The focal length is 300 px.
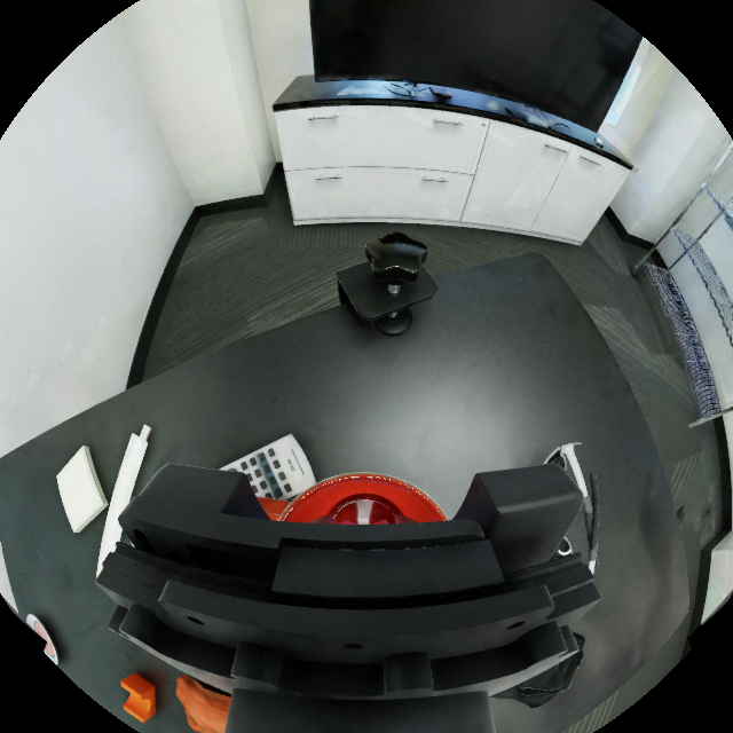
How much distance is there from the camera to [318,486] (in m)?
0.13

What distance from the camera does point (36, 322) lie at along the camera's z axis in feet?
1.72

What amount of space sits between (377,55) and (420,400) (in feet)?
4.53

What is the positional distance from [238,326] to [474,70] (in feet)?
5.21

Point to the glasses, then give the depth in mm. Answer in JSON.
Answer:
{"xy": [573, 460], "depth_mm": 183}

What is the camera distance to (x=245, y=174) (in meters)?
1.35

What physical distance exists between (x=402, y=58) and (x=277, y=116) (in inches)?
22.95

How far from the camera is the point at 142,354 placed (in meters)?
1.15

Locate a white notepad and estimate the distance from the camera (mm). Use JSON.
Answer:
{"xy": [79, 512], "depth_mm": 194}

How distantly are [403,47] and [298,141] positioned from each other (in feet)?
2.08

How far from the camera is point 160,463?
234 mm

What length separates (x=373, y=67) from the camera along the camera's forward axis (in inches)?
30.93

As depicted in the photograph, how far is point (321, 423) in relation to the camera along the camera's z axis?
0.25m

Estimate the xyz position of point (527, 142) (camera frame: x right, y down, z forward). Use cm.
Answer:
(74.8, -104.1, 96.0)

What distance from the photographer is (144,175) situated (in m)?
0.96

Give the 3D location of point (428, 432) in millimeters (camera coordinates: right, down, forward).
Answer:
(54, 57, 249)

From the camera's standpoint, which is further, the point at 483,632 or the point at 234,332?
the point at 234,332

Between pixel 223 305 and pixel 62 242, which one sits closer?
pixel 62 242
